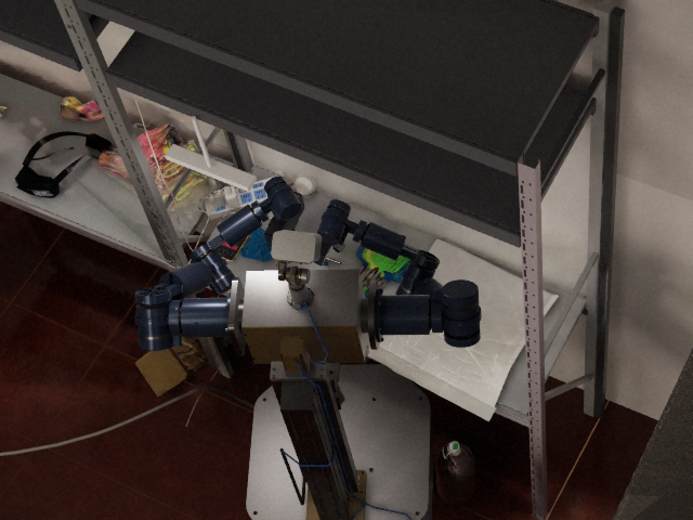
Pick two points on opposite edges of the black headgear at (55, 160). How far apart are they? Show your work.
True span ≈ 26.4 cm
Endpoints: (22, 190), (86, 134)
Span in the image = √((86 − 22)² + (190 − 134)²) = 85 px
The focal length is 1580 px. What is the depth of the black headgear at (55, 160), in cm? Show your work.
Distance from the camera = focal length × true span / span in the image = 1580 × 26.4 / 85 = 490.7 cm
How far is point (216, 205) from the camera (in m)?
4.708
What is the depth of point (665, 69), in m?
3.508
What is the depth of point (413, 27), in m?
3.414
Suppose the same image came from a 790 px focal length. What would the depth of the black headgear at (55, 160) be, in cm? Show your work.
Distance from the camera = focal length × true span / span in the image = 790 × 26.4 / 85 = 245.4 cm
